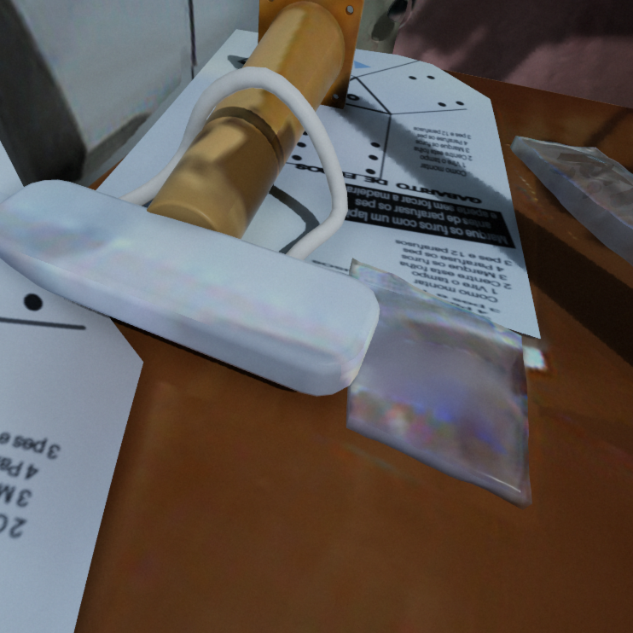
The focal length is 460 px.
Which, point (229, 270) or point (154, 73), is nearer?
point (229, 270)

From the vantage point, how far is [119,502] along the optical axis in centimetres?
12.3

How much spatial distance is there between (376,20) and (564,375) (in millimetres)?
794

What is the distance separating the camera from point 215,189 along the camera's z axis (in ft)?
0.558

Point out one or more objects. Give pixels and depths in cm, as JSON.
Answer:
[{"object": "clear bag", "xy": [456, 369], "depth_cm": 15.6}, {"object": "white elongated block", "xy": [76, 226], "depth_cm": 15.6}]

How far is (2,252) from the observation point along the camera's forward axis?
147 millimetres

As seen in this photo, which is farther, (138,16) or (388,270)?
(138,16)

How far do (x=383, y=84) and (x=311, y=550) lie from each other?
31.7 centimetres

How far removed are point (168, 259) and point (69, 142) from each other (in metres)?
0.145

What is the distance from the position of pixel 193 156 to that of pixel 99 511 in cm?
13.3

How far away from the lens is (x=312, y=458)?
142 millimetres

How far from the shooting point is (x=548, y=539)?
13.6 cm

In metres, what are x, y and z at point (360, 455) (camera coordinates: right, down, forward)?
(0.014, 0.045, 0.146)

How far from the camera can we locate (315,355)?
13.2cm

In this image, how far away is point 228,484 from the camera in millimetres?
132

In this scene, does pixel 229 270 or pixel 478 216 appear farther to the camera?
pixel 478 216

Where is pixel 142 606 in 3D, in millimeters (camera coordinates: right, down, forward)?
(-45, 74, 106)

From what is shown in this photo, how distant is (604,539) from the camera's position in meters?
0.139
